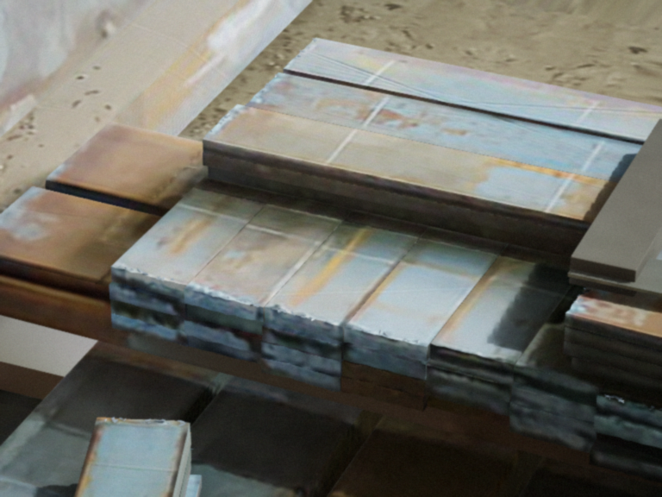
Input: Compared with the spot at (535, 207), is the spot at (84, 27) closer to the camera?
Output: no
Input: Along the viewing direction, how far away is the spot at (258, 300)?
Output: About 1.106m.
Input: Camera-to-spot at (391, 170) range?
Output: It's 1.166m away.
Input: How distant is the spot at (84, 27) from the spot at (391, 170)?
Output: roughly 0.324m
